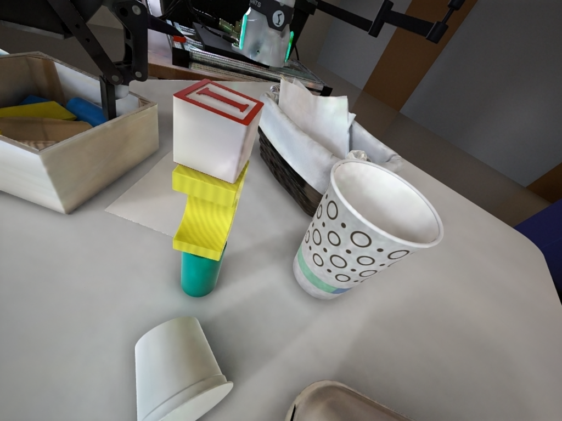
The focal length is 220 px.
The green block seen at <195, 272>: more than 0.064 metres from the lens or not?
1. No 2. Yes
2. Yes
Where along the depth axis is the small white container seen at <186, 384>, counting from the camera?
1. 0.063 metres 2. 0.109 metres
2. 0.109 metres
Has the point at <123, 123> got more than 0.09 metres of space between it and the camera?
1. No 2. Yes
2. Yes
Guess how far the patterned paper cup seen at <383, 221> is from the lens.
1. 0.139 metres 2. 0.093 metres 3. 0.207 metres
3. 0.207 metres
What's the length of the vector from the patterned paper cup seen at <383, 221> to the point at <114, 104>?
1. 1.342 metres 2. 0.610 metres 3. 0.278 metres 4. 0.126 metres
3. 0.278 metres
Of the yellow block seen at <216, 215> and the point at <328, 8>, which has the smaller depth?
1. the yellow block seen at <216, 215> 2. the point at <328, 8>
1. the yellow block seen at <216, 215>
